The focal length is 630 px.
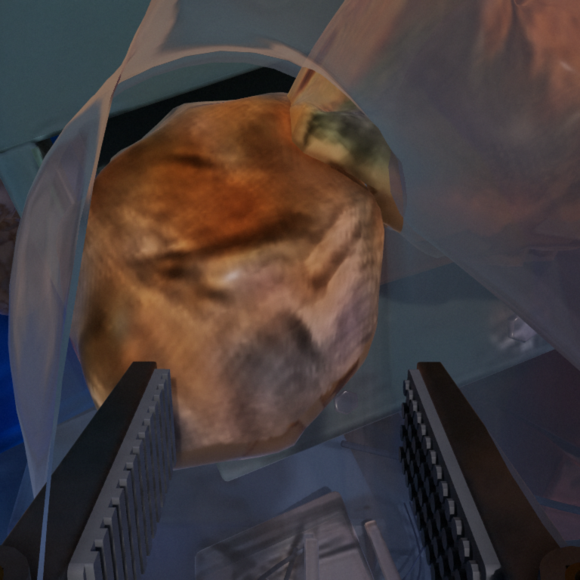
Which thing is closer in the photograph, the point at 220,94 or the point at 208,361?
the point at 208,361

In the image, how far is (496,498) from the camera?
3.43 inches

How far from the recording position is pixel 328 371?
0.590ft

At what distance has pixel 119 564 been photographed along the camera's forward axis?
0.291ft

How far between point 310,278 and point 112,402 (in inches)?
2.56

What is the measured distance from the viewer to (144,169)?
0.167m

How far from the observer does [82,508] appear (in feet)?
0.279

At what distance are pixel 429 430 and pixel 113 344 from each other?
8.2 centimetres

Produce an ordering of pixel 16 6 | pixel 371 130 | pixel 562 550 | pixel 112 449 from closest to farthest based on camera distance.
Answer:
pixel 562 550, pixel 112 449, pixel 371 130, pixel 16 6

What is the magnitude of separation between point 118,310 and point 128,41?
0.336ft

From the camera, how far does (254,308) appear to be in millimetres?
154

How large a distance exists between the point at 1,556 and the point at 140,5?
0.596ft

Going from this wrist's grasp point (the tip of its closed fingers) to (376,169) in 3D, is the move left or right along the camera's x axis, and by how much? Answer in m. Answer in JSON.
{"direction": "right", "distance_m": 0.023}

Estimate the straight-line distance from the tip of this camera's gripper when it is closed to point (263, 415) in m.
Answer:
0.039

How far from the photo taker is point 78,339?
16.5cm

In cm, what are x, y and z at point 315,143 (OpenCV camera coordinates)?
(0.7, -3.8, 16.4)

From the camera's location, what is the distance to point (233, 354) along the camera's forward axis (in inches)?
6.13

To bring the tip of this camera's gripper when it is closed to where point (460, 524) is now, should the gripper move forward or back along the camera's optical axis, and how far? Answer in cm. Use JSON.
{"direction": "back", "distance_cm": 4.4}

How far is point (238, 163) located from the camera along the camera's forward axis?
0.547ft

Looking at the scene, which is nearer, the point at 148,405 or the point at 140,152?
the point at 148,405

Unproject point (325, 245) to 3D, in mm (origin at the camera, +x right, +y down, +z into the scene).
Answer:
(9, -12, 162)

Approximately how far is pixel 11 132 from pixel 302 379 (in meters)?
0.130

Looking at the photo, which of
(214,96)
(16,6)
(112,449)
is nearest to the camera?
(112,449)

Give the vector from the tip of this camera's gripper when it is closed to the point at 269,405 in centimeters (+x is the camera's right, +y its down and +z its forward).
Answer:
(-0.5, 0.5, 3.6)

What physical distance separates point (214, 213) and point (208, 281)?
1.9 centimetres

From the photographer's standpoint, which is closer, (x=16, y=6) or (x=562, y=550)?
(x=562, y=550)

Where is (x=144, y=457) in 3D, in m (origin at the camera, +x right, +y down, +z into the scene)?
(-0.024, 0.028, 0.106)
